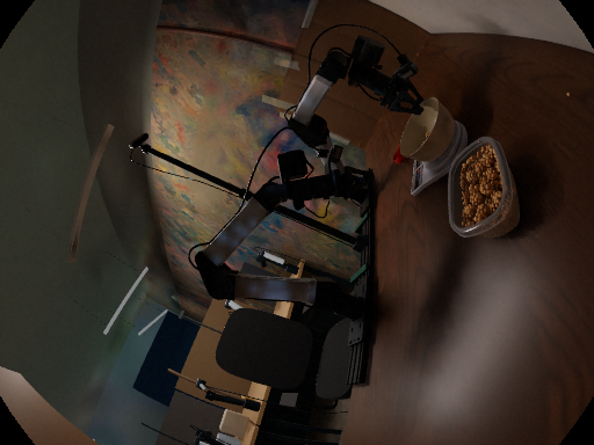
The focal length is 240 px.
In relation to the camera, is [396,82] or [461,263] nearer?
[461,263]

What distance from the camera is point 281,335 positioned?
53.63 inches

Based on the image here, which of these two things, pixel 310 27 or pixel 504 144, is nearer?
pixel 504 144

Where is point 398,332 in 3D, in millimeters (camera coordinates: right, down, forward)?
(213, 231, 430)

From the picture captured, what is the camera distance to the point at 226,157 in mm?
1641

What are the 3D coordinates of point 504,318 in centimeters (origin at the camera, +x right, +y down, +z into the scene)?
(27.6, 12.8, 21.2)

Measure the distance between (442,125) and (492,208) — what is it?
220mm

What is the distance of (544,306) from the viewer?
156mm

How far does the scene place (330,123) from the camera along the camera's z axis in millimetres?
1310

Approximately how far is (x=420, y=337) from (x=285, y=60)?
1.356m

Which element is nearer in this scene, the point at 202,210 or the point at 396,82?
the point at 396,82

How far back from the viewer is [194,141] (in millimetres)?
1599

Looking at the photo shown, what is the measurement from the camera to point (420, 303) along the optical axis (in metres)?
0.407

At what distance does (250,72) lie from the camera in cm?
118.0

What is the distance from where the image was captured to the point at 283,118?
1357 millimetres

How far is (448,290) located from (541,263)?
0.601 feet

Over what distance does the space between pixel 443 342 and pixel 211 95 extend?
5.407ft

